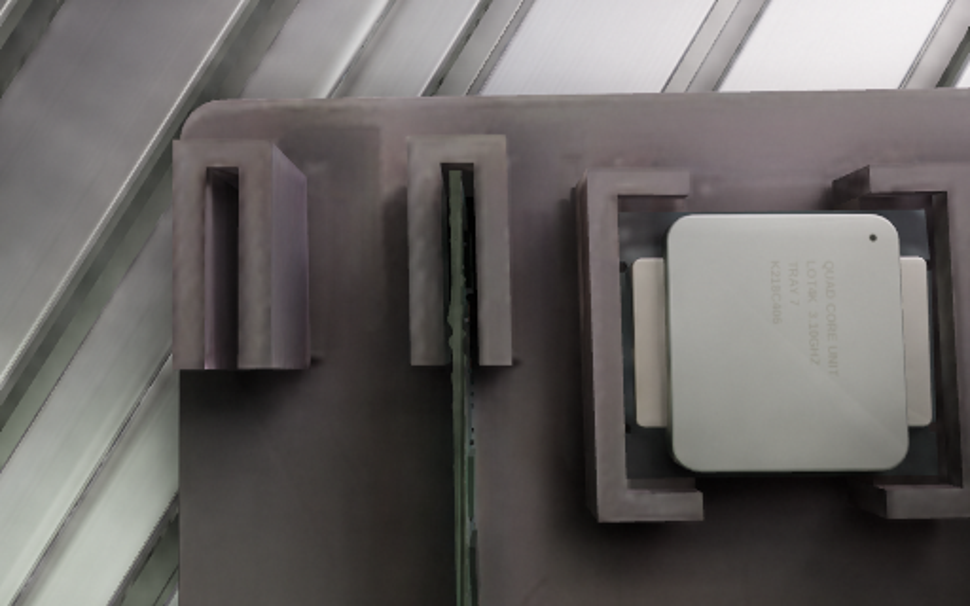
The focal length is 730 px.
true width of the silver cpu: 5 cm
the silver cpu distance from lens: 12 cm
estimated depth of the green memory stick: 10 cm
